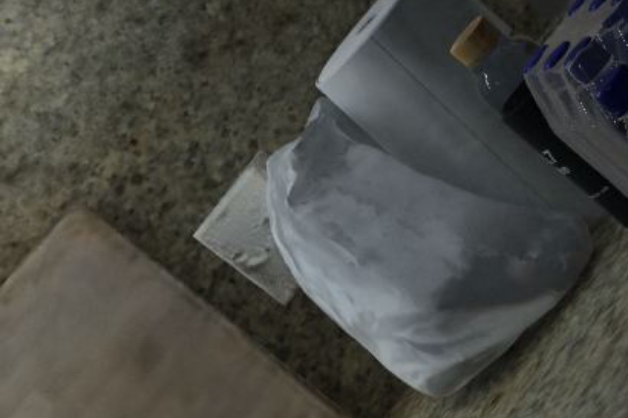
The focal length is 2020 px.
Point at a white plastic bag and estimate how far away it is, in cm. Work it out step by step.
Location: (489, 267)
Edge pixels: (266, 194), (536, 320)
Size in pixels = sqrt((536 - 266)**2 + (320 - 194)**2) = 298 px
Real size ~ 27.2 cm
Distance from the camera = focal length * real size / size in pixels = 2020 * 27.2 / 298 = 184.4 cm
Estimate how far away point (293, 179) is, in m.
1.797
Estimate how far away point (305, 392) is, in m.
1.930
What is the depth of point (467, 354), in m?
1.760
